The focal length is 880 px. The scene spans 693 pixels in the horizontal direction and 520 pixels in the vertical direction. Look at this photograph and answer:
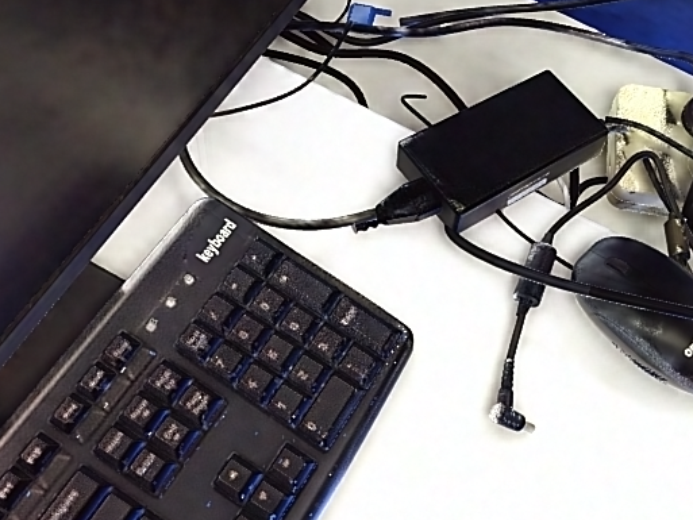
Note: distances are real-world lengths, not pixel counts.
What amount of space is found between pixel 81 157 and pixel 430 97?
0.36 meters

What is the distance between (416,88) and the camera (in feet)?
2.12

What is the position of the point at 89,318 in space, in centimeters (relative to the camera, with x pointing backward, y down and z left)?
(-49.5, 3.1, 14.0)

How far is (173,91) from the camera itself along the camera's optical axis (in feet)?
1.19

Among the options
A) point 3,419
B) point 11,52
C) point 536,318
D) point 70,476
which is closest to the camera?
point 11,52

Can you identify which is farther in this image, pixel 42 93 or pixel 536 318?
pixel 536 318

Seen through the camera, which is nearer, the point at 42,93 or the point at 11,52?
the point at 11,52

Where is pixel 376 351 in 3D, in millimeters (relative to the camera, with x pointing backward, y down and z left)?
(-480, 49, -17)

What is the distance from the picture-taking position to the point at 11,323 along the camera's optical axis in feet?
1.14

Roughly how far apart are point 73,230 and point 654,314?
0.30 meters

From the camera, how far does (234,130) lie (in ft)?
1.84

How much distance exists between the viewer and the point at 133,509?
17.14 inches

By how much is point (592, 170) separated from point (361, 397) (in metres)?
0.26

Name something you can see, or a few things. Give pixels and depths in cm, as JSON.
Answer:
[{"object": "charger", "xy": [474, 146], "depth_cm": 52.6}]

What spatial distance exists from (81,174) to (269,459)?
19.0cm

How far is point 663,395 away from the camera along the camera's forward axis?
0.49m

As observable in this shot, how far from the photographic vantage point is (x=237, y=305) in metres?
0.48

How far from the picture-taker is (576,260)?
52.5cm
